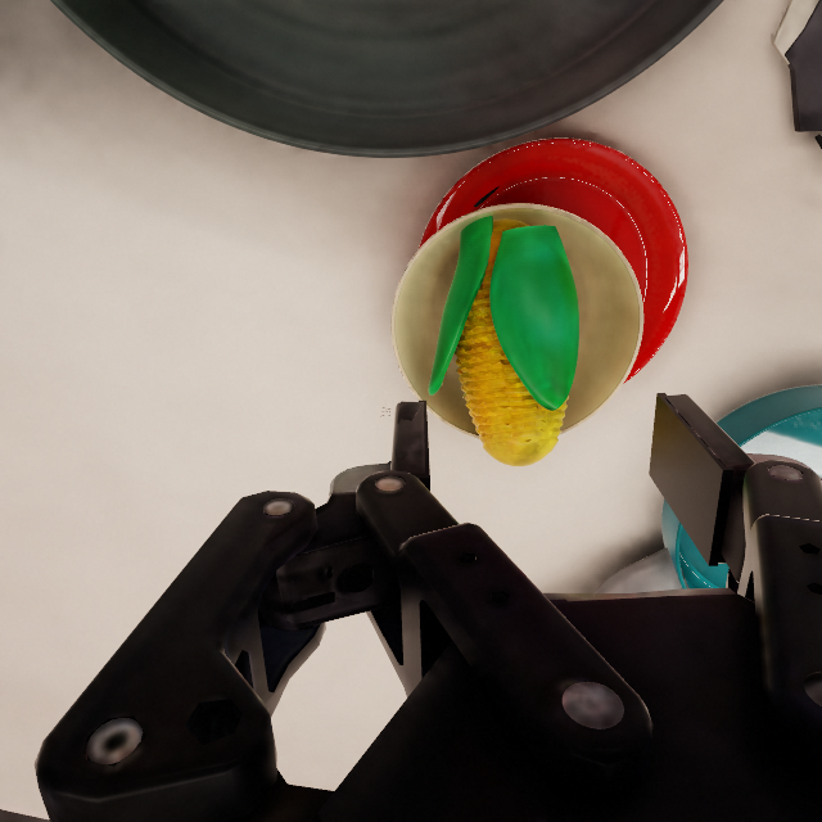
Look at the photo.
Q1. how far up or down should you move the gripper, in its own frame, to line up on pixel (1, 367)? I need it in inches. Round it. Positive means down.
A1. +1

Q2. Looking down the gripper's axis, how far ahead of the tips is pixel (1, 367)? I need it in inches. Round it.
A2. 4

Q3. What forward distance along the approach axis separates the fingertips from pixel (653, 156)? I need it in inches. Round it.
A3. 4

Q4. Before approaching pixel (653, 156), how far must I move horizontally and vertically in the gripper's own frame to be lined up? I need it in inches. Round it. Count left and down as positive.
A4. (-2, -2)

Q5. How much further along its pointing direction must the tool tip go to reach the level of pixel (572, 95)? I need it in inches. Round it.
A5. 3

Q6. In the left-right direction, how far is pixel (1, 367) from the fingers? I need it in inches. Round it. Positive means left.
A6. +7

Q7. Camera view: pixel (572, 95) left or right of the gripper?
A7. right

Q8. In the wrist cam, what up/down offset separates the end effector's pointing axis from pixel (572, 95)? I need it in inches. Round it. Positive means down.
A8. -3

